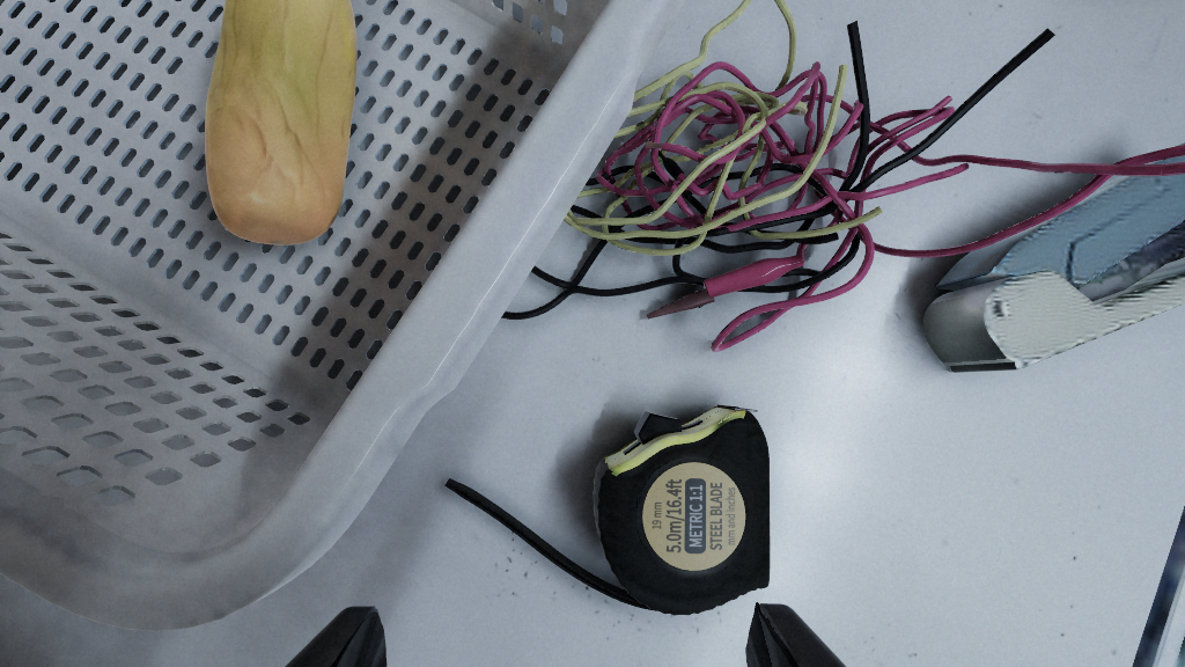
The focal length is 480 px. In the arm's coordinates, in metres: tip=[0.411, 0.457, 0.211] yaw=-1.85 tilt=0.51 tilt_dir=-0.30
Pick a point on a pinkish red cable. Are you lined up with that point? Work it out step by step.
Pinkish red cable: pixel (1109, 169)
Going straight down, the gripper lands at: (571, 486)
Error right in the picture ≈ 0.146 m
Error up in the picture ≈ 0.104 m
Picture right, in the arm's axes = (cos(yaw), sin(yaw)) = (cos(-1.85), sin(-1.85)) = (-0.276, -0.961)
Picture up, in the arm's axes = (-sin(yaw), cos(yaw)) = (0.961, -0.276)
Move = error right × picture right + error up × picture up = 0.146 × (-0.276, -0.961) + 0.104 × (0.961, -0.276) = (0.060, -0.169) m
New position = tip + move = (0.411, 0.457) + (0.060, -0.169) = (0.471, 0.288) m
Length of the move = √(0.060² + (-0.169)²) = 0.179 m
Lined up (within 0.02 m)? 0.179 ≥ 0.02, so no
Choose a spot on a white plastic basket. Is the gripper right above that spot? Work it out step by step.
White plastic basket: pixel (183, 539)
Going straight down, the gripper lands at: (571, 486)
Error right in the picture ≈ -0.097 m
Error up in the picture ≈ 0.005 m, after correcting for the viewing angle (in raw pixels, the point is below the landing spot)
Picture right, in the arm's axes = (cos(yaw), sin(yaw)) = (cos(-1.85), sin(-1.85)) = (-0.276, -0.961)
Picture up, in the arm's axes = (-sin(yaw), cos(yaw)) = (0.961, -0.276)
Move = error right × picture right + error up × picture up = -0.097 × (-0.276, -0.961) + 0.005 × (0.961, -0.276) = (0.032, 0.092) m
New position = tip + move = (0.411, 0.457) + (0.032, 0.092) = (0.443, 0.549) m
Length of the move = √(0.032² + 0.092²) = 0.097 m
Lined up (within 0.02 m)? 0.097 ≥ 0.02, so no
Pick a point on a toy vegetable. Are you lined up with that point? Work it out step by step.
Toy vegetable: pixel (310, 81)
Going straight down, the gripper lands at: (571, 486)
Error right in the picture ≈ -0.105 m
Error up in the picture ≈ 0.163 m
Picture right, in the arm's axes = (cos(yaw), sin(yaw)) = (cos(-1.85), sin(-1.85)) = (-0.276, -0.961)
Picture up, in the arm's axes = (-sin(yaw), cos(yaw)) = (0.961, -0.276)
Move = error right × picture right + error up × picture up = -0.105 × (-0.276, -0.961) + 0.163 × (0.961, -0.276) = (0.186, 0.056) m
New position = tip + move = (0.411, 0.457) + (0.186, 0.056) = (0.597, 0.513) m
Length of the move = √(0.186² + 0.056²) = 0.194 m
Lined up (within 0.02 m)? 0.194 ≥ 0.02, so no
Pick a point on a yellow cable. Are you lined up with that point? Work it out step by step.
Yellow cable: pixel (838, 96)
Going straight down, the gripper lands at: (571, 486)
Error right in the picture ≈ 0.093 m
Error up in the picture ≈ 0.147 m
Picture right, in the arm's axes = (cos(yaw), sin(yaw)) = (cos(-1.85), sin(-1.85)) = (-0.276, -0.961)
Picture up, in the arm's axes = (-sin(yaw), cos(yaw)) = (0.961, -0.276)
Move = error right × picture right + error up × picture up = 0.093 × (-0.276, -0.961) + 0.147 × (0.961, -0.276) = (0.116, -0.130) m
New position = tip + move = (0.411, 0.457) + (0.116, -0.130) = (0.527, 0.327) m
Length of the move = √(0.116² + (-0.130)²) = 0.174 m
Lined up (within 0.02 m)? 0.174 ≥ 0.02, so no
